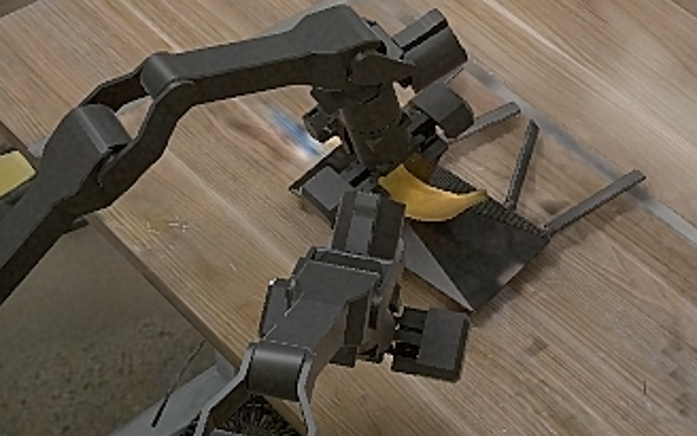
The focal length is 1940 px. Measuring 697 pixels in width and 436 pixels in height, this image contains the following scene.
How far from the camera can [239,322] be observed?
196.0cm

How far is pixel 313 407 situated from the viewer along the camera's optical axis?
6.182ft

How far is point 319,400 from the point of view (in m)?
1.890

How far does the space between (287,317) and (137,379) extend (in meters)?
1.586

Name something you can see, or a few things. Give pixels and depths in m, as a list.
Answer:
- router (468, 273): 1.967 m

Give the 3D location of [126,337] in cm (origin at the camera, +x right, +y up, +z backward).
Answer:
(-35.0, -18.7, -309.0)

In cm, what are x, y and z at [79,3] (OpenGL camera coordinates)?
(-31.9, 25.5, -230.7)

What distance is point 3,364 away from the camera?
10.015 ft

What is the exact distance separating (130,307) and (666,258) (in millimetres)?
1310

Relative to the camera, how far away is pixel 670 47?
7.387 ft

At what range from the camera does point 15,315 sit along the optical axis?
312.2 cm

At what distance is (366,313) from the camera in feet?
5.106

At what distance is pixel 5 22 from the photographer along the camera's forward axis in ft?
7.489
